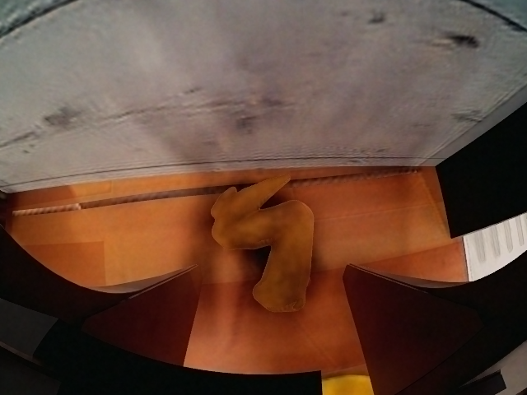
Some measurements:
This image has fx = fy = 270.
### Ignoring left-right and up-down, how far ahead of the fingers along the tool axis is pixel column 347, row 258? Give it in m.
0.012 m

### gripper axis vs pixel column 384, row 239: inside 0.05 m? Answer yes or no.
no

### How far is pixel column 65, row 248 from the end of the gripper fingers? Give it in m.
0.138 m

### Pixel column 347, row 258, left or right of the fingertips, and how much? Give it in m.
0.042 m right

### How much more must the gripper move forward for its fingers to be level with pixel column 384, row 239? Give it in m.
0.020 m

